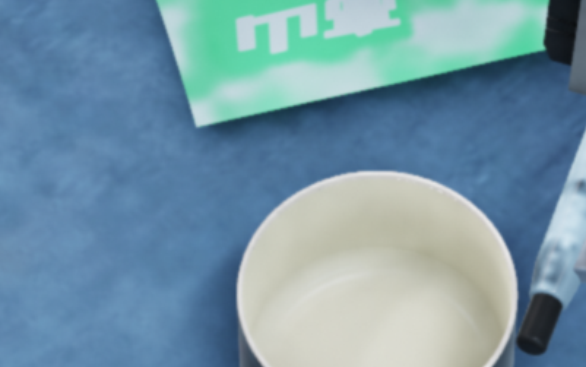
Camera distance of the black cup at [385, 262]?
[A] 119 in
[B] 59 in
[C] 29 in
C
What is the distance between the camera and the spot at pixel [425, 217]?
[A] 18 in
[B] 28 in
B
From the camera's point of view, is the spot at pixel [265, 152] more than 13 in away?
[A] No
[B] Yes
B
